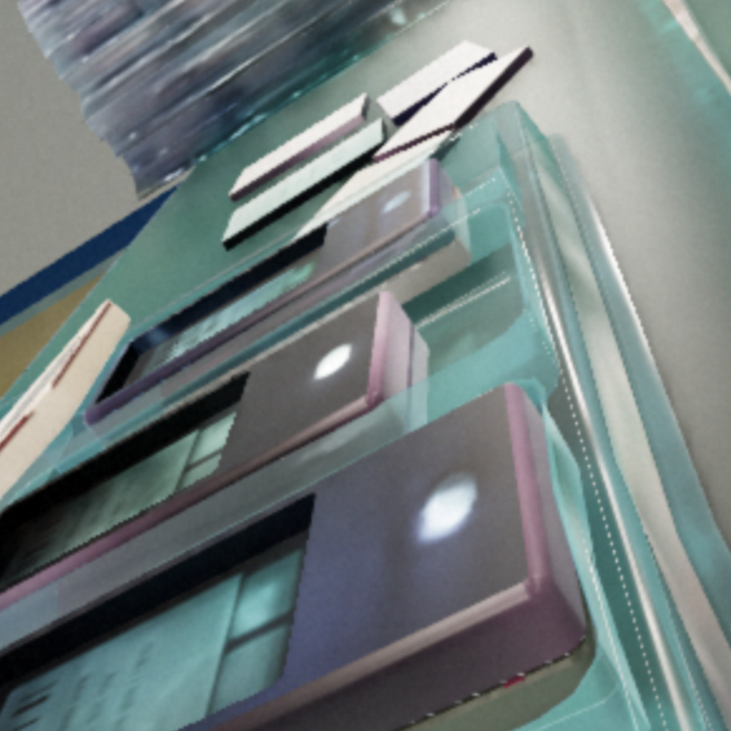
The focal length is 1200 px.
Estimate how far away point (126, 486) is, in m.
0.25
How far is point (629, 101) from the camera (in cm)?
32.9
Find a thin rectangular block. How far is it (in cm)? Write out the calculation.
Position in the image: (345, 164)
Edge pixels: (223, 236), (386, 133)
Apparent span = sqrt((386 - 223)^2 + (236 - 133)^2) = 193 px
Actual span ≈ 7.8 cm
Depth = focal length * actual span / apparent span = 1200 * 7.8 / 193 = 48.5 cm
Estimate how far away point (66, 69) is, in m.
0.83
